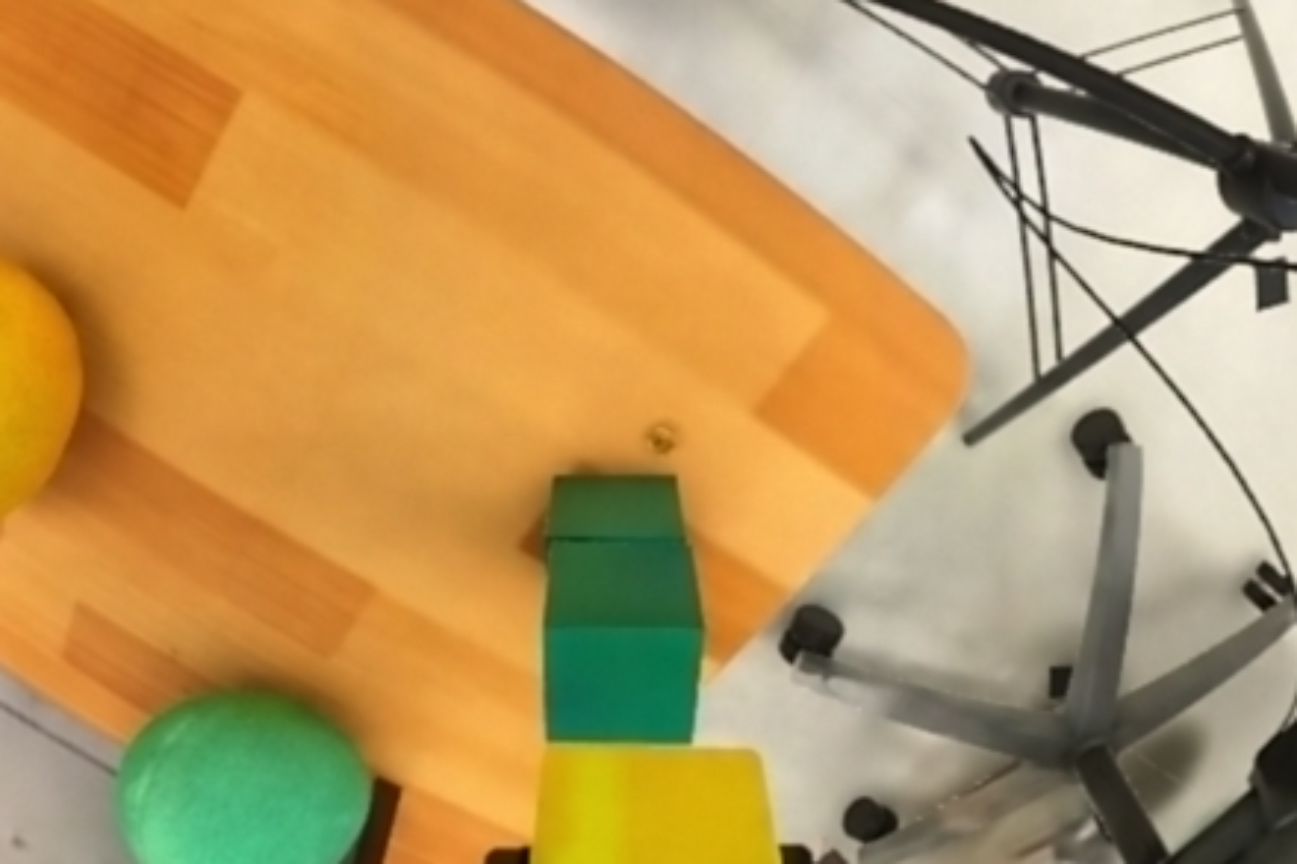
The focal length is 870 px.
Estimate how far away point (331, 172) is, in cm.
16.9
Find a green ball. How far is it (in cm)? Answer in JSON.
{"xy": [249, 762], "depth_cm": 18.9}
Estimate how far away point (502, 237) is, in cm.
17.7
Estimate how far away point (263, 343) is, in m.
0.186
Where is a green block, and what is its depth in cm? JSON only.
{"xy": [652, 600], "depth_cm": 15.9}
